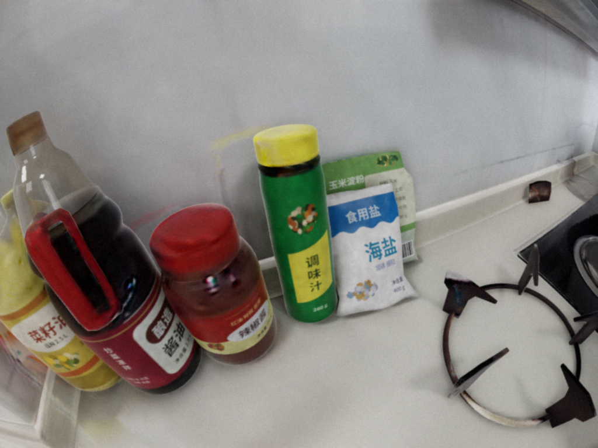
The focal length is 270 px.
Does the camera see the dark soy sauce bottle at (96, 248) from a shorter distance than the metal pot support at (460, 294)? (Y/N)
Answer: Y.
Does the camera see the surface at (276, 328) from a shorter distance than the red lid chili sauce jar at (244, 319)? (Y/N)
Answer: N.
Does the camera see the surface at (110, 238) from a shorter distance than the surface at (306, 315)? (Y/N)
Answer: Y.
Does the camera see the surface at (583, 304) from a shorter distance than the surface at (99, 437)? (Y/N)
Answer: N.
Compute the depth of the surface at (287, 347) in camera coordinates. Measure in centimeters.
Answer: 28.2
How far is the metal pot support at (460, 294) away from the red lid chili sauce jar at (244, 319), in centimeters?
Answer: 23.1
